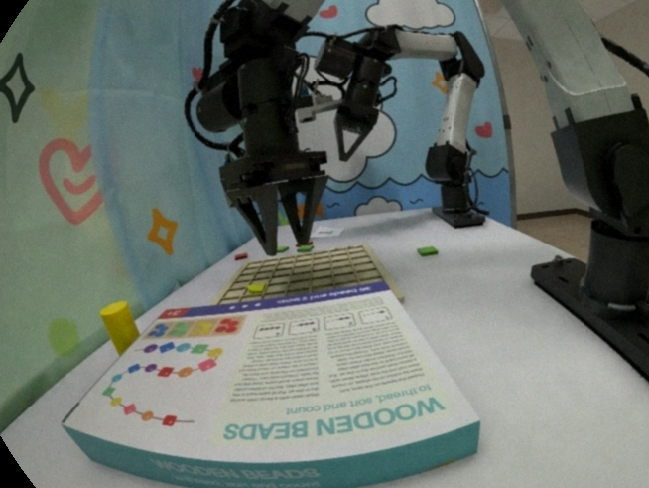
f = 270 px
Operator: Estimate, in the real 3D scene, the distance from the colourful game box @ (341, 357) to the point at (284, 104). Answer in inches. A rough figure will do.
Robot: 9 inches.
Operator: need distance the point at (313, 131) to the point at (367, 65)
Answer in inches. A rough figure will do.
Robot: 13 inches.
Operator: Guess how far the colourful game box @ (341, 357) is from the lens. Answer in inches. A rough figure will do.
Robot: 6 inches.
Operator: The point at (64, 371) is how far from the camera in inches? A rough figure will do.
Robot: 7 inches.
